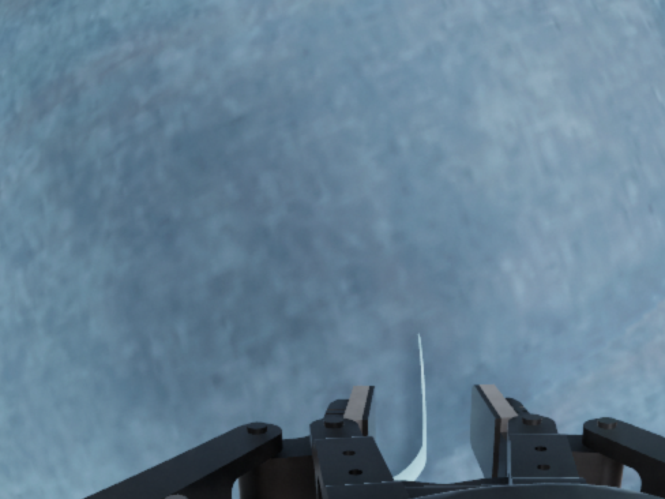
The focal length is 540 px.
1. What's the distance from my viewpoint to the surface at (269, 466)?
(A) 11.9 cm
(B) 7.3 cm
A
2. Going by depth from the camera, is the surface at (335, 471) the nearer one relative to the surface at (352, 434)?
(A) Yes
(B) No
A
3. For the surface at (303, 453) and the surface at (489, 480), which is farther from the camera?
(A) the surface at (303, 453)
(B) the surface at (489, 480)
A
4. In this picture, how far from the camera is the surface at (338, 423)?
(A) 12.5 cm
(B) 8.2 cm
A
5. how far between the surface at (489, 480) and the surface at (338, 423)
(A) 4.2 cm
(B) 2.0 cm
A
6. Could you check if the surface at (623, 442) is closer to the camera than 20 cm?
(A) Yes
(B) No
A
7. How much is the distance from the surface at (335, 471) to the surface at (303, 453)?
(A) 3.5 cm
(B) 6.9 cm
A
